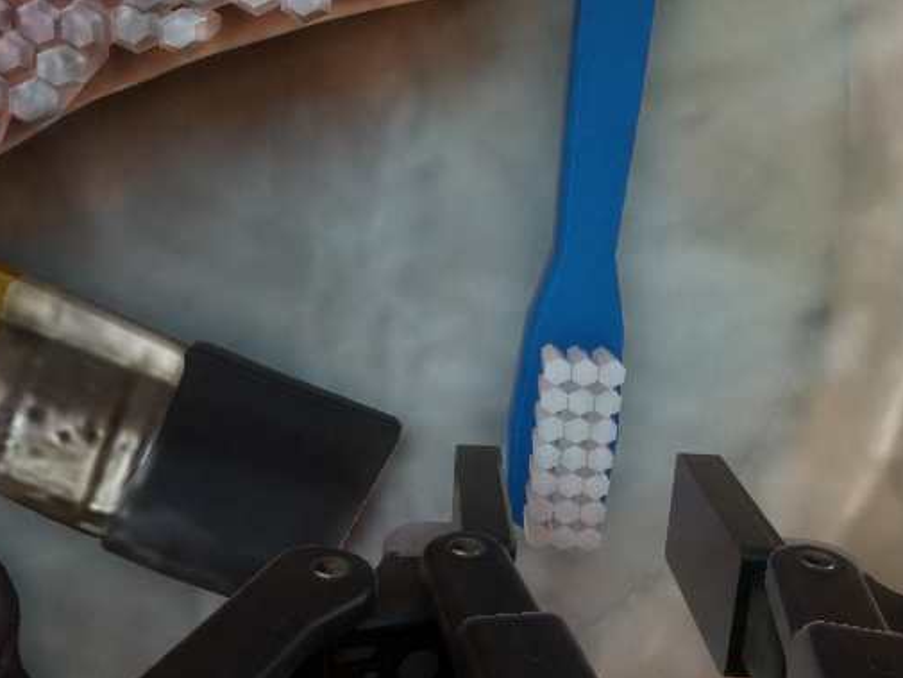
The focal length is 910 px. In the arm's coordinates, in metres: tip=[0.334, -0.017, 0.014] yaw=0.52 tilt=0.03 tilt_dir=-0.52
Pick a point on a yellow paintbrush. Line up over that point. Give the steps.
Yellow paintbrush: pixel (11, 380)
Where the gripper would land: (565, 451)
Offset right in the image ≈ -0.119 m
Offset up in the image ≈ 0.007 m
Image right, in the arm's axes = (cos(yaw), sin(yaw)) = (cos(0.52), sin(0.52)) = (0.868, 0.497)
Image up, in the arm's axes = (-sin(yaw), cos(yaw)) = (-0.497, 0.868)
Move = offset right × image right + offset up × image up = -0.119 × (0.868, 0.497) + 0.007 × (-0.497, 0.868) = (-0.107, -0.053) m
New position = tip + move = (0.334, -0.017) + (-0.107, -0.053) = (0.227, -0.070) m
Length of the move = √((-0.107)² + (-0.053)²) = 0.119 m
Lined up before moving (within 0.02 m)? 0.119 ≥ 0.02, so no
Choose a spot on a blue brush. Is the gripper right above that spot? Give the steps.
Blue brush: pixel (603, 110)
Where the gripper would land: (565, 451)
Offset right in the image ≈ 0.003 m
Offset up in the image ≈ 0.069 m
Image right, in the arm's axes = (cos(yaw), sin(yaw)) = (cos(0.52), sin(0.52)) = (0.868, 0.497)
Image up, in the arm's axes = (-sin(yaw), cos(yaw)) = (-0.497, 0.868)
Move = offset right × image right + offset up × image up = 0.003 × (0.868, 0.497) + 0.069 × (-0.497, 0.868) = (-0.032, 0.061) m
New position = tip + move = (0.334, -0.017) + (-0.032, 0.061) = (0.302, 0.044) m
Length of the move = √((-0.032)² + 0.061²) = 0.069 m
Lined up (within 0.02 m)? 0.069 ≥ 0.02, so no
